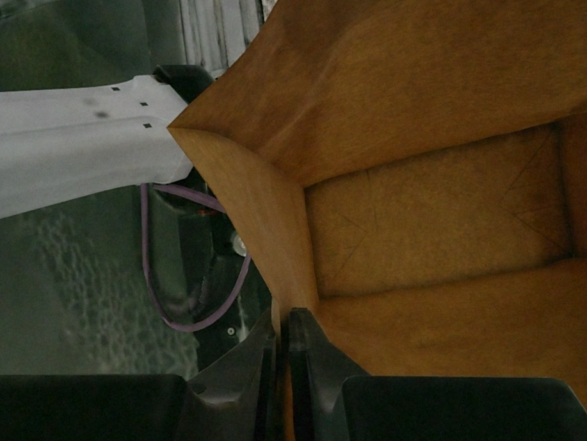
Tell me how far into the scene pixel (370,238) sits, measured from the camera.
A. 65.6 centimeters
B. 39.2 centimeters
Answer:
B. 39.2 centimeters
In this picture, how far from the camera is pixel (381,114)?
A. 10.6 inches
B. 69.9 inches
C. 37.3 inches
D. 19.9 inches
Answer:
A. 10.6 inches
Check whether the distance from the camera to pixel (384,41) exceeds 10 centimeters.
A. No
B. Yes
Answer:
B. Yes
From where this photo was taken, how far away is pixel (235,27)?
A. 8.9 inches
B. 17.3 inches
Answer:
B. 17.3 inches
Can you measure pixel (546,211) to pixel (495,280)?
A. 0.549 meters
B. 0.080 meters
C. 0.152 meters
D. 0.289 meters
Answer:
B. 0.080 meters
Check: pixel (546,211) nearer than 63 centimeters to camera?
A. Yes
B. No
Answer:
A. Yes
